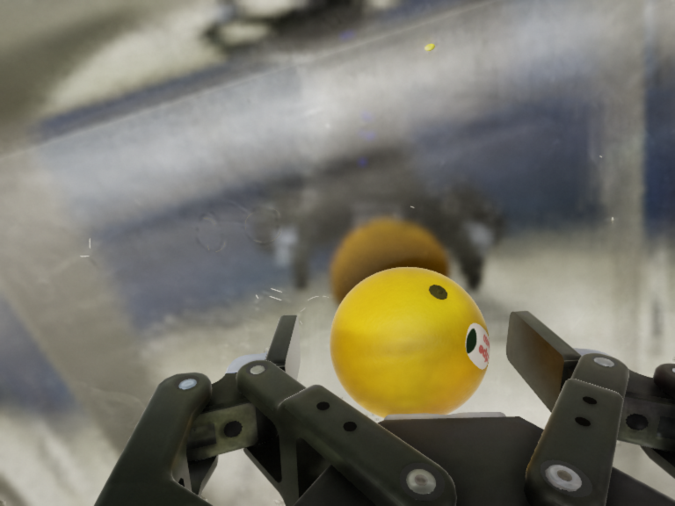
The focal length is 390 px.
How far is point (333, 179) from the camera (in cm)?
15.9
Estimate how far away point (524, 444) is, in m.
0.084
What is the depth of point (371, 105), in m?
0.148
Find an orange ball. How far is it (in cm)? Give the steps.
Location: (385, 332)
Edge pixels: (329, 346), (488, 337)
Apparent size = √((488 − 329)² + (346 − 337)²) = 159 px
Physical size ≈ 5.8 cm
Depth = focal length × physical size / apparent size = 390 × 5.8 / 159 = 14.2 cm
